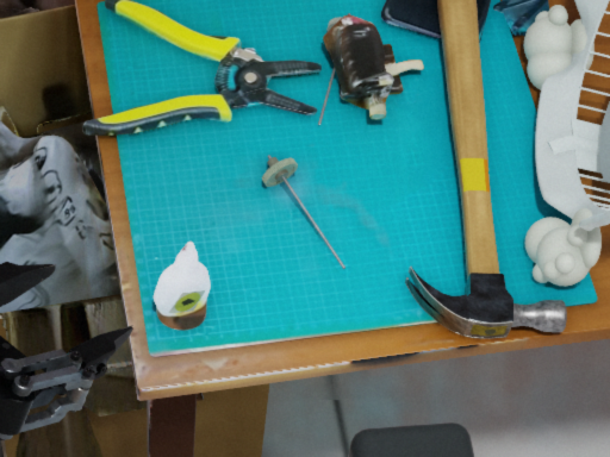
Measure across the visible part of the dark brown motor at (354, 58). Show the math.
Actual span ≈ 6.9 cm
Endpoints: (324, 35), (399, 93)
Span in pixels = √((399 - 324)² + (93 - 35)²) = 95 px
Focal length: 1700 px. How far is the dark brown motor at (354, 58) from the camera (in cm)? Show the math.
Distance from the camera = focal length · actual span / span in pixels = 1700 · 6.9 / 95 = 123.5 cm
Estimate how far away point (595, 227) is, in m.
1.122
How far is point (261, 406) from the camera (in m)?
1.417
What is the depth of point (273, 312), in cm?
112.3
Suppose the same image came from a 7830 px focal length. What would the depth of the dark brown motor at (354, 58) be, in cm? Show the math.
Distance from the camera = focal length · actual span / span in pixels = 7830 · 6.9 / 95 = 568.7 cm
